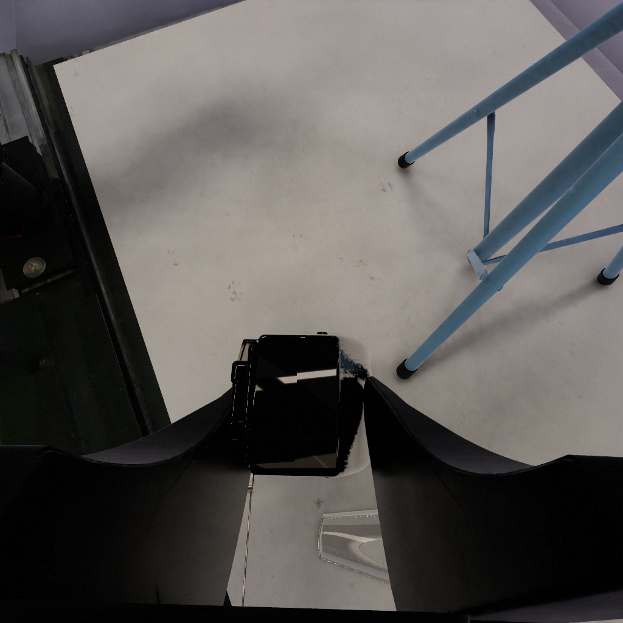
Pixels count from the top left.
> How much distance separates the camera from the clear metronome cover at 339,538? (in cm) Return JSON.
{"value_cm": 32.1}
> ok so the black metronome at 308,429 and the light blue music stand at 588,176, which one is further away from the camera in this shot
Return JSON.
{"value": "light blue music stand"}
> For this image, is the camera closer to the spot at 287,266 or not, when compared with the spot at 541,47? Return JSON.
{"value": true}
